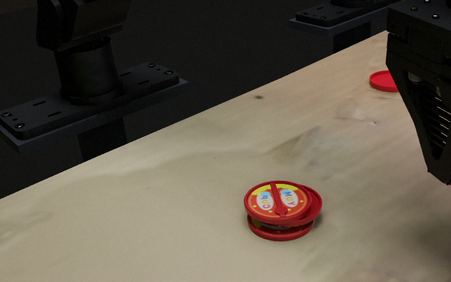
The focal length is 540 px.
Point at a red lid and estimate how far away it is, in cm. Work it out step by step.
Location: (295, 199)
Edge pixels: (243, 202), (311, 202)
Span in pixels = 311 - 243 = 68 px
Real span: about 4.9 cm
Distance = focal length * real span / span in pixels = 540 * 4.9 / 68 = 38.9 cm
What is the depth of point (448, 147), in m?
0.30
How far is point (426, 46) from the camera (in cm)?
26.9
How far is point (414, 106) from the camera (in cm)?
30.7
